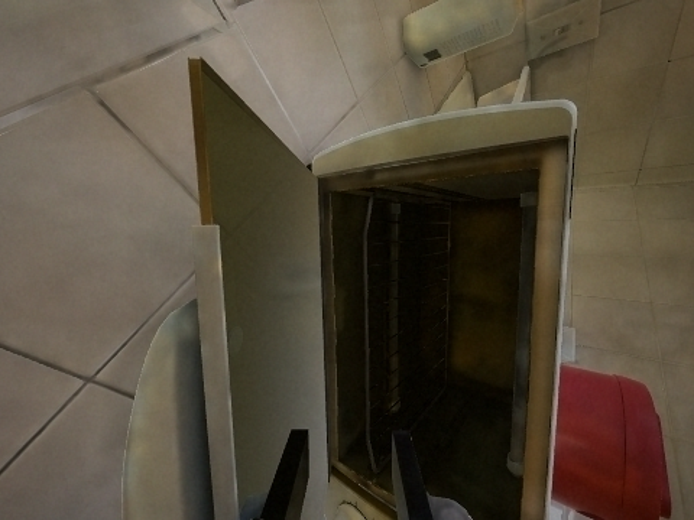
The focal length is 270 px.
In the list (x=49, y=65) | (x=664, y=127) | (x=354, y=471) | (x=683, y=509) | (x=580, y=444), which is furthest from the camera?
(x=664, y=127)

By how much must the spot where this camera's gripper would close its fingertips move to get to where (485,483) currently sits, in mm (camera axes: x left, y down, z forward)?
(-122, 119, 121)

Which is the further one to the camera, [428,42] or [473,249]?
[428,42]

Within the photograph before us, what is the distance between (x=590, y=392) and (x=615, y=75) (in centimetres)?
65.1

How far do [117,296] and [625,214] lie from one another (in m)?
0.887

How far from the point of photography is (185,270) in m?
0.186

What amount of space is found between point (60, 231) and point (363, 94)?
0.306 m

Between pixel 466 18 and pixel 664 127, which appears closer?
pixel 466 18

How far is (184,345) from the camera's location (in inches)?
3.05

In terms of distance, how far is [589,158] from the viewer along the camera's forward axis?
2.072 ft

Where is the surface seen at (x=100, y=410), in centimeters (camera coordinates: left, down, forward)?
(13.4, 8.3, 15.7)

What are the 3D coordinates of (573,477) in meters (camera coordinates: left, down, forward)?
(-0.177, 0.169, 0.201)

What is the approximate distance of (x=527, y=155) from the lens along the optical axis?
14.3 centimetres

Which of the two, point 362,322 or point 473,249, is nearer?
point 362,322

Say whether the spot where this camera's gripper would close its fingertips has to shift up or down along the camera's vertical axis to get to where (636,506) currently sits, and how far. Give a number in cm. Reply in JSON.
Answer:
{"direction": "down", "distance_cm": 9.1}

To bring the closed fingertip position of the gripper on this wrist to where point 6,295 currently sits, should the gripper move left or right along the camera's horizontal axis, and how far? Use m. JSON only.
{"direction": "left", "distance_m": 0.154}

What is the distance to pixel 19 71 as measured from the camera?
12.9cm

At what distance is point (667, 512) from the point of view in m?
0.189

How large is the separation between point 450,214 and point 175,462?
347mm

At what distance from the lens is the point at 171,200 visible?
0.177 metres

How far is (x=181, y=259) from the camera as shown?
0.183 meters

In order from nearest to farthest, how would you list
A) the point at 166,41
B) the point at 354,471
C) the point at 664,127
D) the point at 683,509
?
the point at 166,41 < the point at 354,471 < the point at 683,509 < the point at 664,127

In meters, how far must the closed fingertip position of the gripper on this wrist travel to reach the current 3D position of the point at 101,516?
0.159

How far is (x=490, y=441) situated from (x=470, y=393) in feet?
0.268

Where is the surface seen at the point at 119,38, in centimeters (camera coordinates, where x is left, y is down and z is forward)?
(12.2, -12.0, 15.4)

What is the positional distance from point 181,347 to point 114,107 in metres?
0.154

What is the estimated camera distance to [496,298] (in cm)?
33.3
